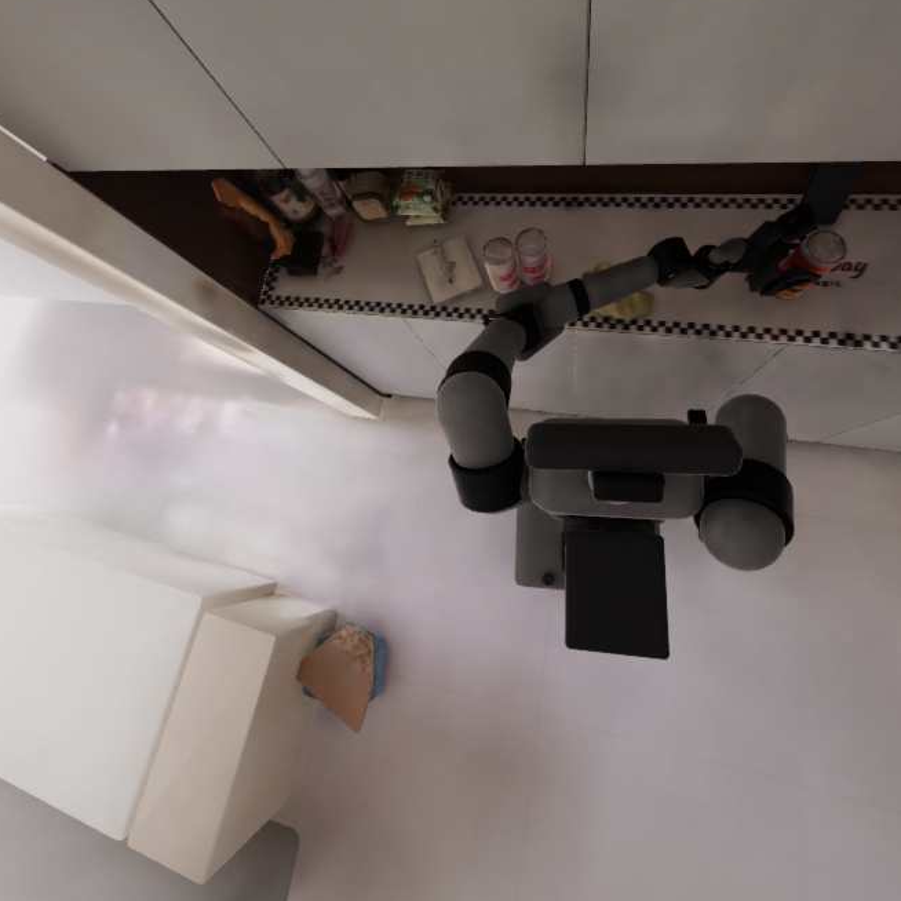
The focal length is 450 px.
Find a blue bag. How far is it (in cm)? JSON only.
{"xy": [334, 670], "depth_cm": 150.8}
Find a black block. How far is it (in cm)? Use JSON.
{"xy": [307, 255], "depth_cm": 111.5}
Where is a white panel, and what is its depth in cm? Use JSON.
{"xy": [657, 393], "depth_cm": 127.7}
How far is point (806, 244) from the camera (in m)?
0.734
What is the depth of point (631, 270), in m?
0.730
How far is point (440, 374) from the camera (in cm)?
145.3
